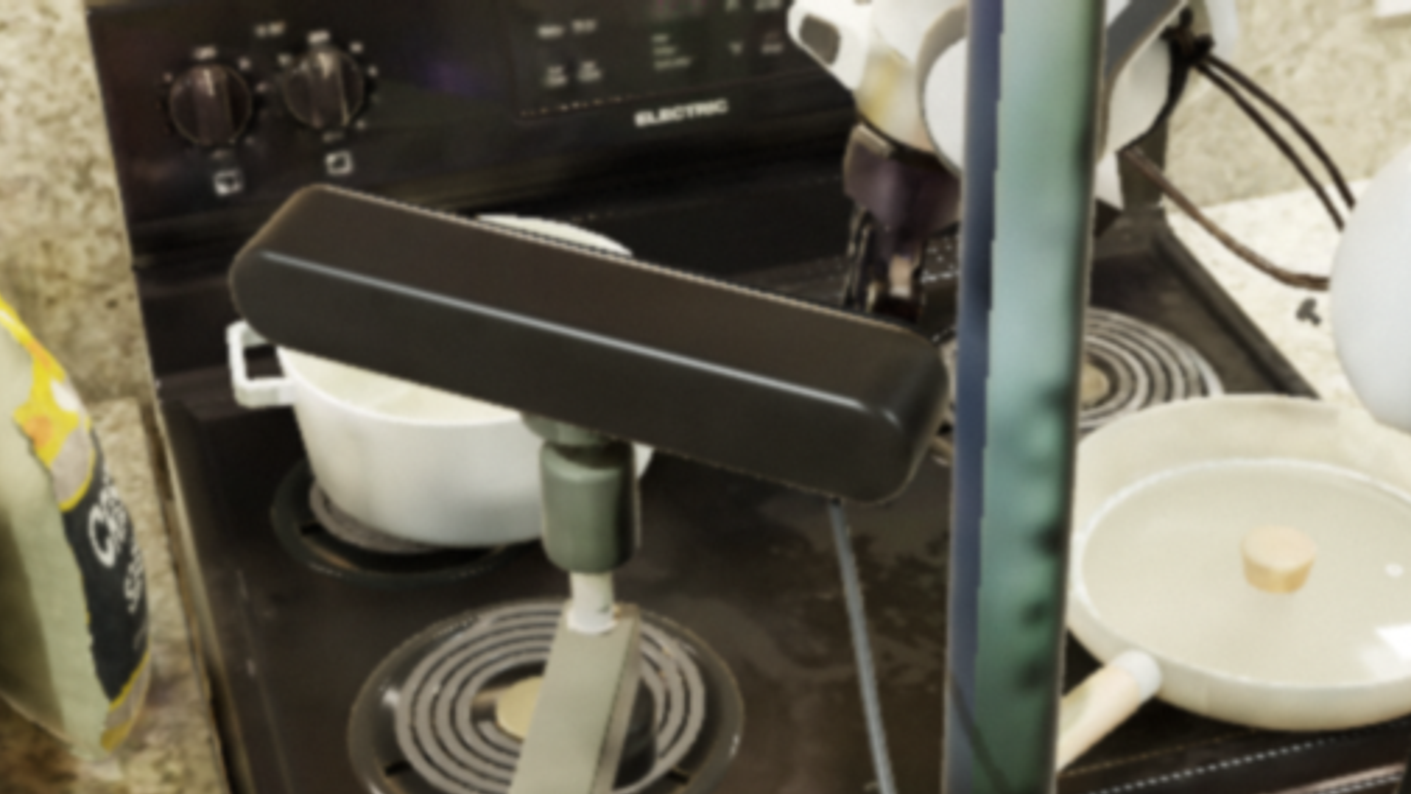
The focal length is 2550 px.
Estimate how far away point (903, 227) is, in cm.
135.7
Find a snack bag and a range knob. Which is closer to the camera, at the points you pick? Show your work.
Snack bag: at (1, 462), depth ~ 144.8 cm
Range knob: at (199, 90), depth ~ 161.1 cm
Depths: 144.8 < 161.1
Answer: snack bag
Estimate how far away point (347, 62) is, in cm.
164.8
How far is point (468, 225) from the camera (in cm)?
61.2
